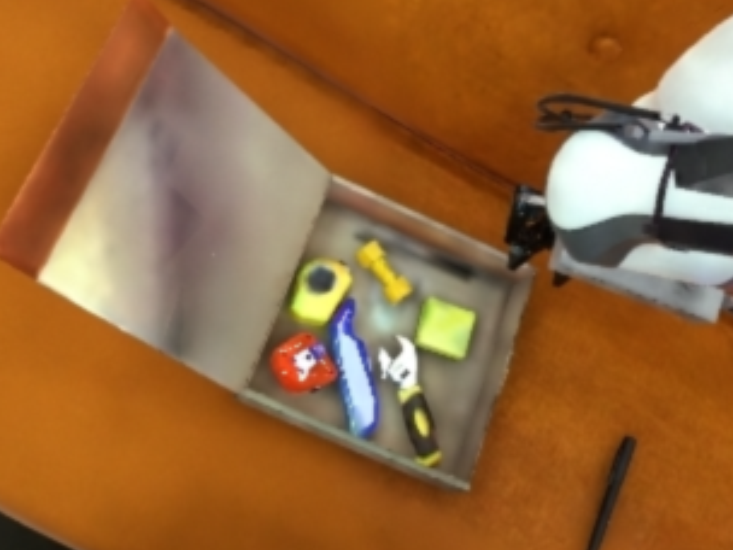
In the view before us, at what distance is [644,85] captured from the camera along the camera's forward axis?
90.0 cm

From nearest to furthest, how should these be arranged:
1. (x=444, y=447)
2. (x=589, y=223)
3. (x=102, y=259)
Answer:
(x=589, y=223) < (x=102, y=259) < (x=444, y=447)

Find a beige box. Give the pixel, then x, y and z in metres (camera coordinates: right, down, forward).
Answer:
(184, 247), at (-0.161, -0.025, 0.815)

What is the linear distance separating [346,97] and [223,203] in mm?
279

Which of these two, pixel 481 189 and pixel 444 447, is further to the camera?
pixel 481 189

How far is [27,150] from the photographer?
3.044 ft

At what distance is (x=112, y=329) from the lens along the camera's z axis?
2.978ft

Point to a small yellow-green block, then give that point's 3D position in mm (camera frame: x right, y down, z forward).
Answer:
(454, 329), at (90, 56, 980)

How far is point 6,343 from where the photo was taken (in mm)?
879

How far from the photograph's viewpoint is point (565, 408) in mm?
1022

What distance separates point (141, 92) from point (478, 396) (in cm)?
46.9

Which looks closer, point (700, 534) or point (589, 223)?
point (589, 223)

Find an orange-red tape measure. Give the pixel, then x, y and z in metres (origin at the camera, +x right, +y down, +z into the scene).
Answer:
(300, 358), at (-0.065, 0.080, 0.909)

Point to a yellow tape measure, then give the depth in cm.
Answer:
(317, 309), 93.9 cm

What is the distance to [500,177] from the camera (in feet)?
3.405

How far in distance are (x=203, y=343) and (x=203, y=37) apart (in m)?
0.382

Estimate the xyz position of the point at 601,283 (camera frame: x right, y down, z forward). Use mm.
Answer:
(174, 6, 705)

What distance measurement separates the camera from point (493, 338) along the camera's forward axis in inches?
39.90

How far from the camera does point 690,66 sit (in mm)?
629

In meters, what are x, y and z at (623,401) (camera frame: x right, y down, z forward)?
(0.279, 0.137, 1.044)

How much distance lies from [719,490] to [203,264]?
619 millimetres

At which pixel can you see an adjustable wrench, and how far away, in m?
[396,370], 0.960 m
